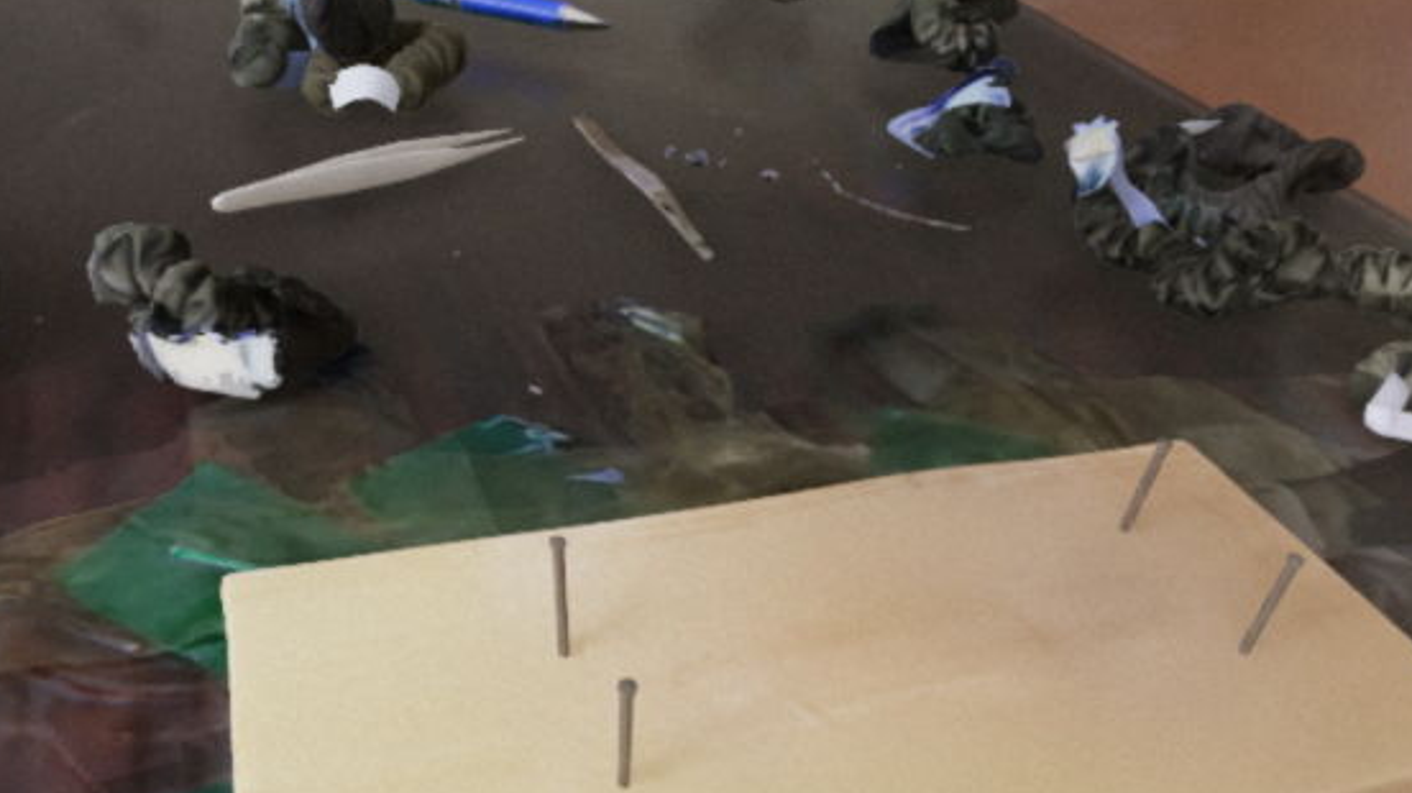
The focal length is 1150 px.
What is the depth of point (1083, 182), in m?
0.33
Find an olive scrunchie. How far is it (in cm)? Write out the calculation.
Location: (1290, 251)
Endpoints: (1079, 182), (1305, 301)
Apparent span = sqrt((1305 - 1079)^2 + (301 - 182)^2) = 255 px
Actual span ≈ 6.8 cm
Distance from the camera = focal length * actual span / apparent span = 1150 * 6.8 / 255 = 30.7 cm
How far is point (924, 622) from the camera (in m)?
0.18
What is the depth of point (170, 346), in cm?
24.0
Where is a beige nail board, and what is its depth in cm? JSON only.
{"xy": [666, 709], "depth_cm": 16.6}
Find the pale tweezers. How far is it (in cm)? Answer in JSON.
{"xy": [341, 180], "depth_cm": 31.9}
